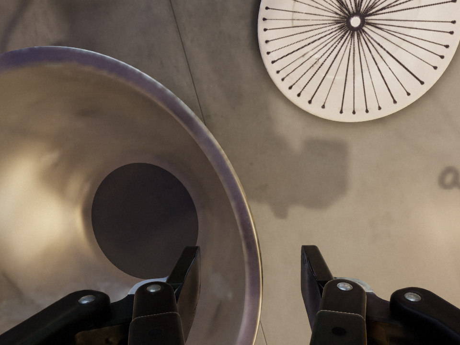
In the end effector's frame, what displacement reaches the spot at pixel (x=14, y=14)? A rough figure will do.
0.16 meters left, 0.13 meters up and 0.11 meters forward, relative to the hand.
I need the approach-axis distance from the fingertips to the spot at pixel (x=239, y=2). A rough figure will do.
Looks like 0.07 meters.
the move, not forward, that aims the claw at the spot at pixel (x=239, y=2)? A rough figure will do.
Roughly 0.01 meters left and 0.13 meters up.
